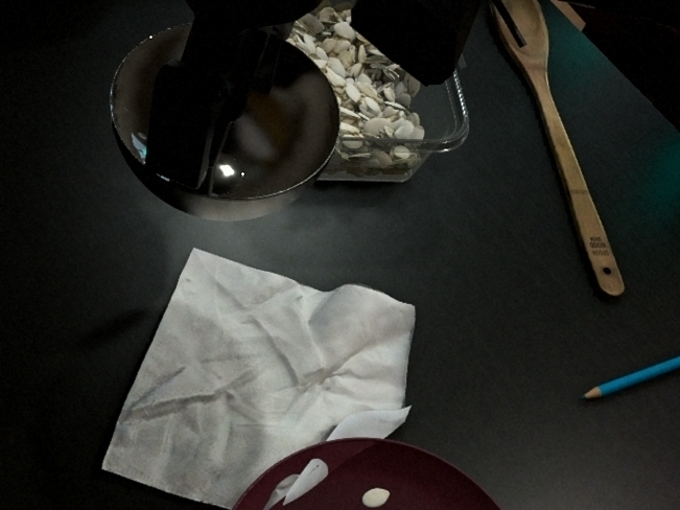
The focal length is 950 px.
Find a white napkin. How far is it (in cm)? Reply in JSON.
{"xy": [319, 366], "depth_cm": 59.2}
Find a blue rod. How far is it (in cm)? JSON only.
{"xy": [646, 375], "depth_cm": 63.8}
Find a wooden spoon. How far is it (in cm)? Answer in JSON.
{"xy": [525, 20], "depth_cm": 80.2}
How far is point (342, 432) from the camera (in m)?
0.566
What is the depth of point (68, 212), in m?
0.624
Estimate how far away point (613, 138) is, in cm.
75.9
